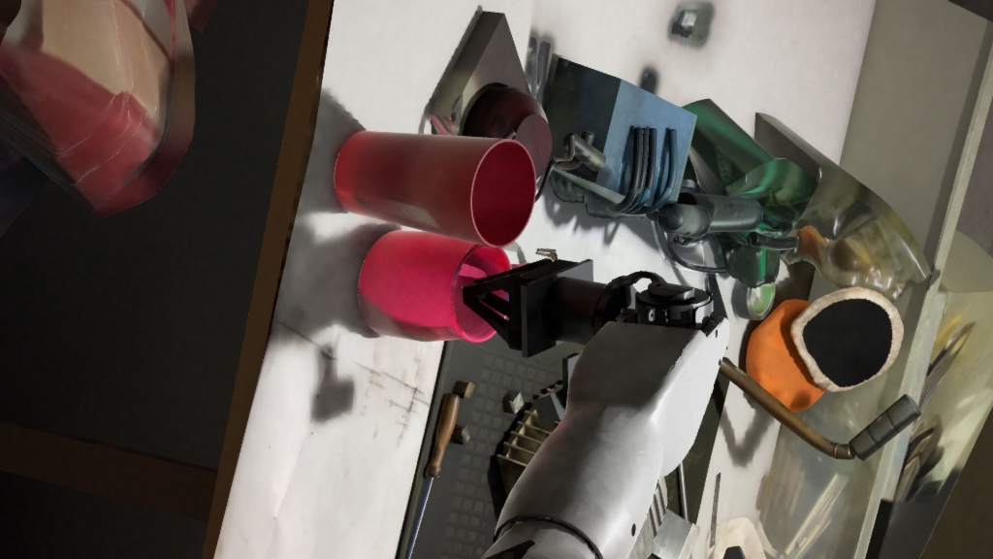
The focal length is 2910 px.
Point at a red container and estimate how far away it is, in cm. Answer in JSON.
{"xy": [406, 190], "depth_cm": 254.7}
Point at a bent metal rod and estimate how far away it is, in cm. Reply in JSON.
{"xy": [903, 411], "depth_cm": 306.1}
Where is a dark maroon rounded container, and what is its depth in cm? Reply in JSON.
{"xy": [469, 110], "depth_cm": 271.6}
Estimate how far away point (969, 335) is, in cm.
329.9
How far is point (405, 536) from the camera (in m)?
2.765
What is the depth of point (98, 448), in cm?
273.6
